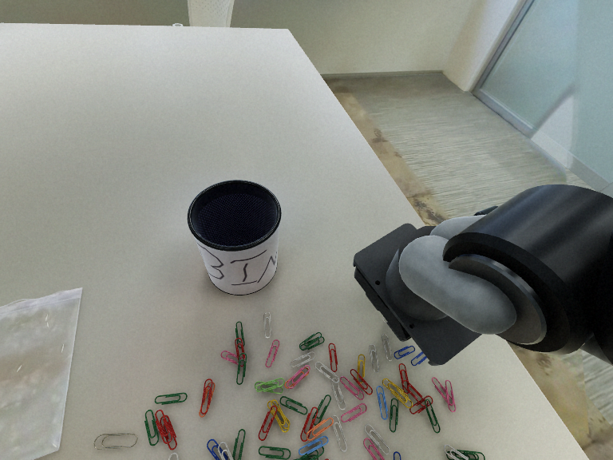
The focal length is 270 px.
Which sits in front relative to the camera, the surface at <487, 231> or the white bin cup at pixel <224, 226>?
the surface at <487, 231>

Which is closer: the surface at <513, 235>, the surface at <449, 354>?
the surface at <513, 235>

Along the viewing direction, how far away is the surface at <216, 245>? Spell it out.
twenty-two centimetres

